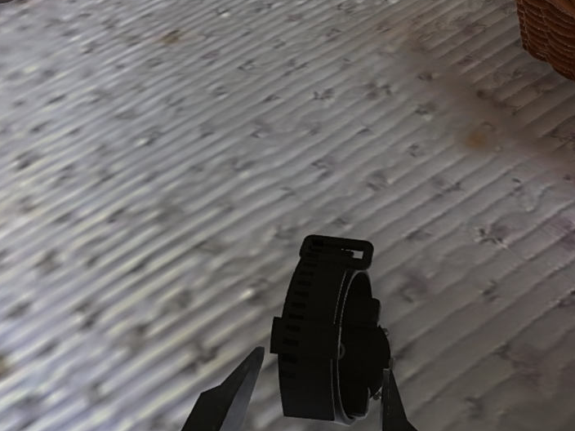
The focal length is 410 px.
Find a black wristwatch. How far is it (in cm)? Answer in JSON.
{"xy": [325, 341], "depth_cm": 14.7}
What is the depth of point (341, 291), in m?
0.160
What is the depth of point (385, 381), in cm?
15.0
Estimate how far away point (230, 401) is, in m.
0.140
